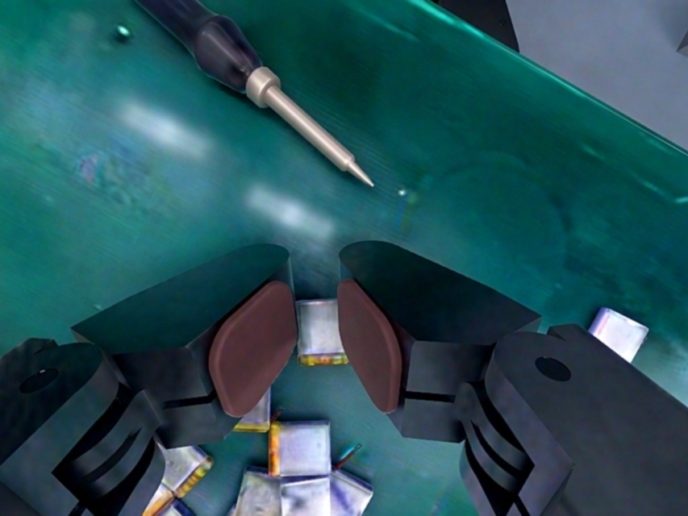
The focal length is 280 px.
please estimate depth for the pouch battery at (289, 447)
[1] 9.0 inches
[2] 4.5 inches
[2] 4.5 inches
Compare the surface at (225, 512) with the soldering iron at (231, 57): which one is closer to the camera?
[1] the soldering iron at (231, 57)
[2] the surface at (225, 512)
[1] the soldering iron at (231, 57)
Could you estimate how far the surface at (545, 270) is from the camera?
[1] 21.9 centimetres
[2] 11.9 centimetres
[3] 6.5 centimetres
[2] 11.9 centimetres
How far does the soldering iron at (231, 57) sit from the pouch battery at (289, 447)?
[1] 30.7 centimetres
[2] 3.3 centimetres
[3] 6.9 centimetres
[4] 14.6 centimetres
[4] 14.6 centimetres
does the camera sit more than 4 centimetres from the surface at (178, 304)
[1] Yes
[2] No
[1] Yes
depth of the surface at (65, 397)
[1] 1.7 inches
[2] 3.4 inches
[1] 1.7 inches
